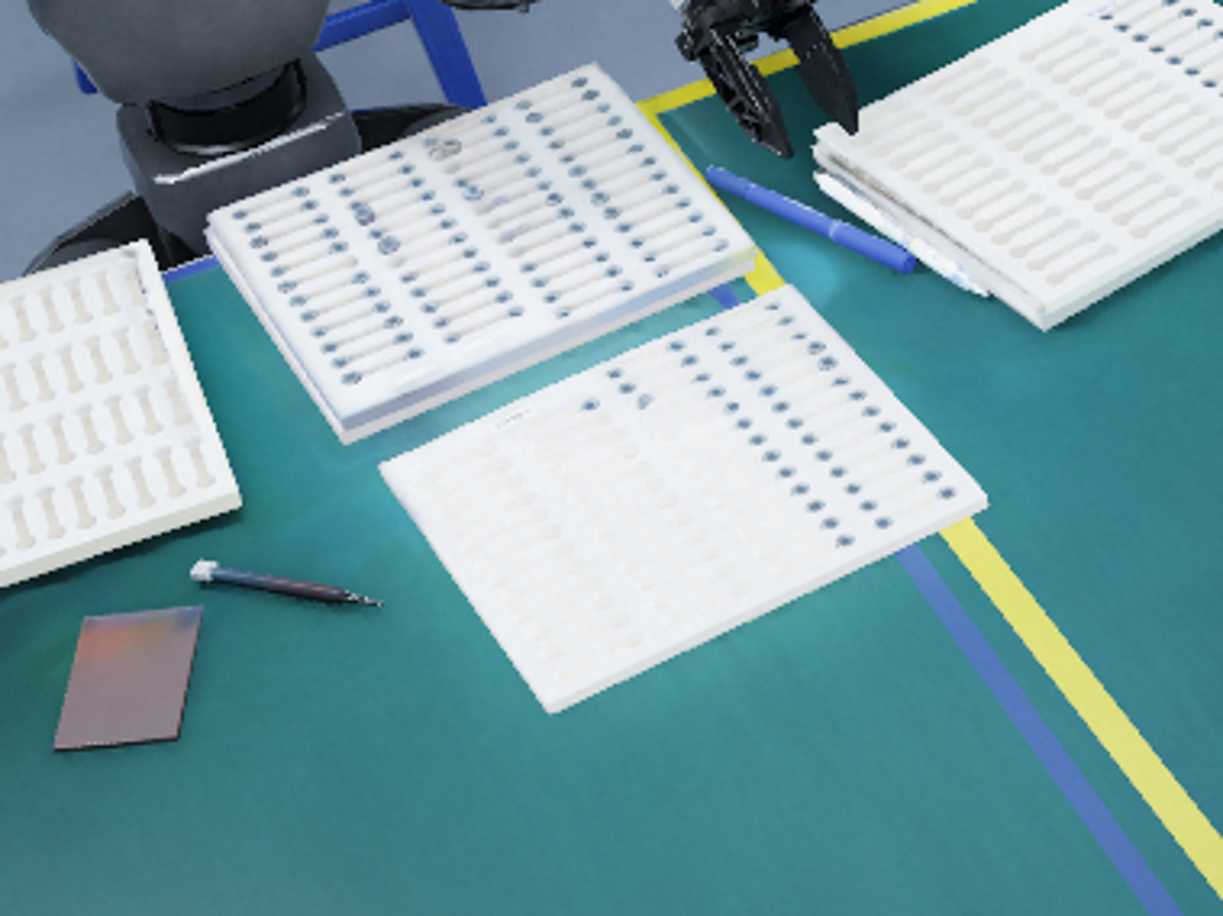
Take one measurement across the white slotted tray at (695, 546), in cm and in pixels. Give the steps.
True size ≈ 24.1 cm
Opposite edges: (465, 590), (887, 389)
Apparent size = √((887 − 465)² + (590 − 389)²) = 467 px
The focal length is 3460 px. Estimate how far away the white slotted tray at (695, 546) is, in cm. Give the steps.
Depth = focal length × true size / apparent size = 3460 × 24.1 / 467 = 178.6 cm
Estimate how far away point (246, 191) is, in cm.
206.8
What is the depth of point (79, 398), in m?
1.843
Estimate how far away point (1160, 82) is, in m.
1.962
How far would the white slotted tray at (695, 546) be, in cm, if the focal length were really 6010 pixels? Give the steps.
Depth = focal length × true size / apparent size = 6010 × 24.1 / 467 = 310.2 cm
